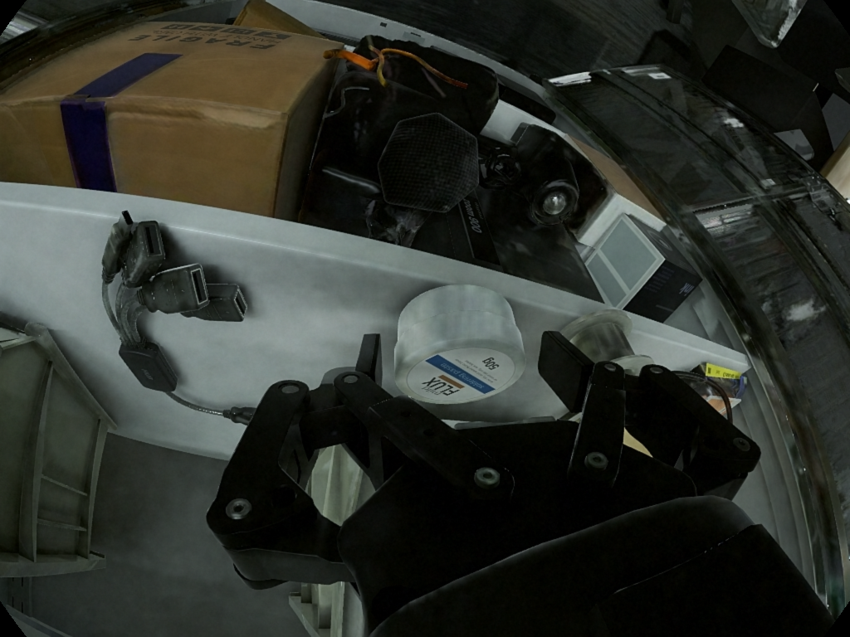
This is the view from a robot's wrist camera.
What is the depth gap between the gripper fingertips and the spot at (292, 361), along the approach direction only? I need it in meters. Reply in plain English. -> The spot at (292, 361) lies ahead of the gripper tips, along the gripper axis, by 0.031 m.
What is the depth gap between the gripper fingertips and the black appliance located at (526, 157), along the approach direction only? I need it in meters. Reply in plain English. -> The black appliance located at (526, 157) lies ahead of the gripper tips, along the gripper axis, by 0.317 m.
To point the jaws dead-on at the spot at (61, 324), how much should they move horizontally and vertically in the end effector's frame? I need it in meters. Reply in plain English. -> To line the gripper up with the spot at (61, 324) in its own frame, it should move 0.263 m to the left and 0.013 m up.
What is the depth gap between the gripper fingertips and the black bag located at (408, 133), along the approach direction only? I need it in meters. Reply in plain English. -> The black bag located at (408, 133) lies ahead of the gripper tips, along the gripper axis, by 0.197 m.
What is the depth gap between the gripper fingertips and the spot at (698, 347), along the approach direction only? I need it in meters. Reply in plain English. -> The spot at (698, 347) lies ahead of the gripper tips, along the gripper axis, by 0.051 m.
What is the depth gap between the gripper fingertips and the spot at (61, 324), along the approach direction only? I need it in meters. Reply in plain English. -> The spot at (61, 324) lies ahead of the gripper tips, along the gripper axis, by 0.006 m.
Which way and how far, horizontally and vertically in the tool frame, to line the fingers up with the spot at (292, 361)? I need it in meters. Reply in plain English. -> The in-plane displacement from the gripper axis to the spot at (292, 361) amounts to 0.093 m to the left and 0.023 m down.
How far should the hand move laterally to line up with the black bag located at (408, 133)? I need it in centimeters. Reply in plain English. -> The off-center distance of the black bag located at (408, 133) from the gripper centerline is 1.8 cm to the left.
